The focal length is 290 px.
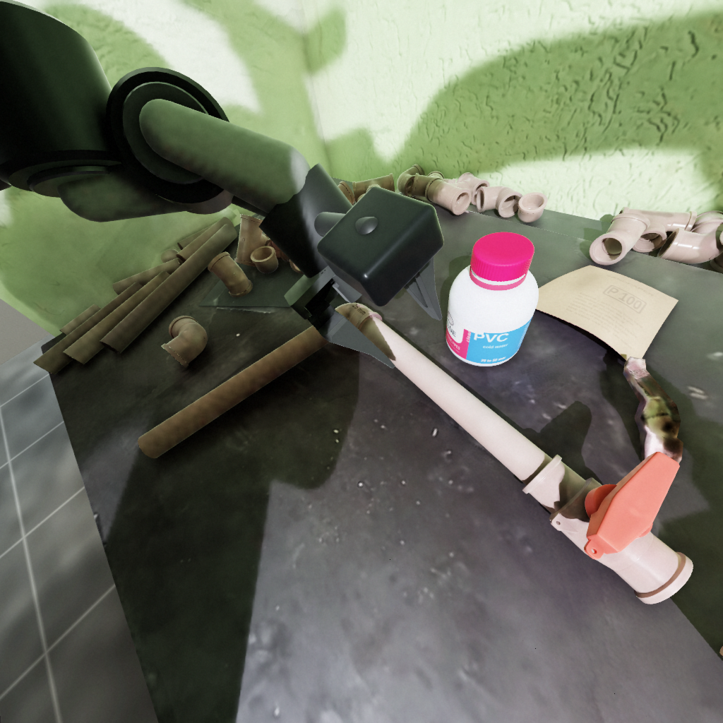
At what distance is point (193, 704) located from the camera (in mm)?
183

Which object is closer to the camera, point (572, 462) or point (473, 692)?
point (473, 692)

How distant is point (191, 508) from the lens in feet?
0.84

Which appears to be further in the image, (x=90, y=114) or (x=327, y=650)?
(x=327, y=650)

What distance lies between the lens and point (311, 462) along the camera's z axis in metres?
0.26

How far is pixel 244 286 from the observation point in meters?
0.42

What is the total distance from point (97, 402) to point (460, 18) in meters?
0.67

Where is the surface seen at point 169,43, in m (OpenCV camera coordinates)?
(-0.274, -0.453, 0.413)

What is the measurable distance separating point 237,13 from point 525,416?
710mm

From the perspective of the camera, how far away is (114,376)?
0.37 m

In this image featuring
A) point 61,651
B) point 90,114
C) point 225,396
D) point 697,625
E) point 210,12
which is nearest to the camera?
point 90,114

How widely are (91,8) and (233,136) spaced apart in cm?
46.3

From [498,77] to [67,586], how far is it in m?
1.66

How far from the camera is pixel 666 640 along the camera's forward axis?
0.16 m

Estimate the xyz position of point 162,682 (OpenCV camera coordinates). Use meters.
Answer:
(-0.131, 0.212, 0.192)

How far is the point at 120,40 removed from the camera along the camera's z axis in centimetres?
38.0

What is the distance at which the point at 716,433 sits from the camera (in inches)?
8.57
